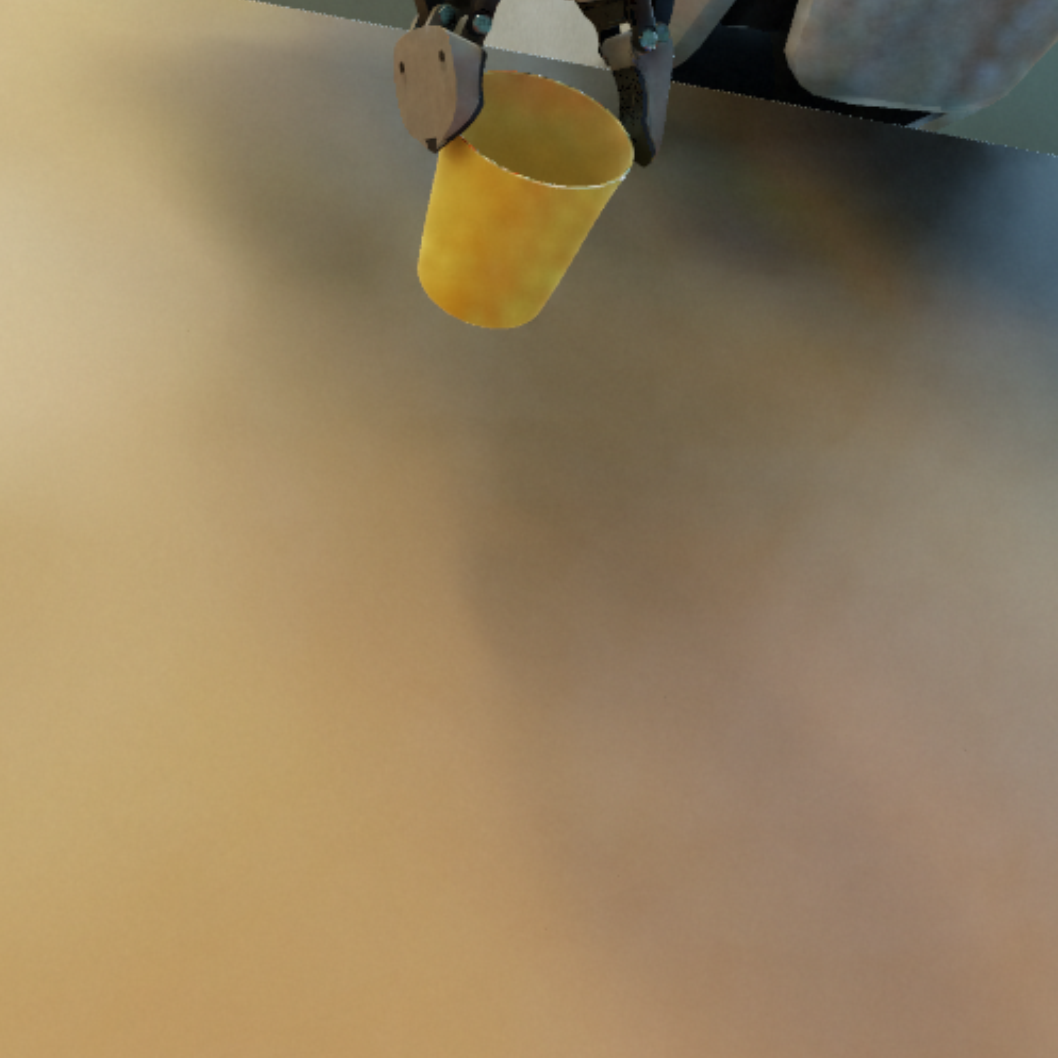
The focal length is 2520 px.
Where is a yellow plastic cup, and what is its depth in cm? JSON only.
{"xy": [541, 199], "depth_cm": 97.5}
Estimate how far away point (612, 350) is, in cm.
116.7
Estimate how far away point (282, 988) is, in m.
0.842
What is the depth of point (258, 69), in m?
1.275
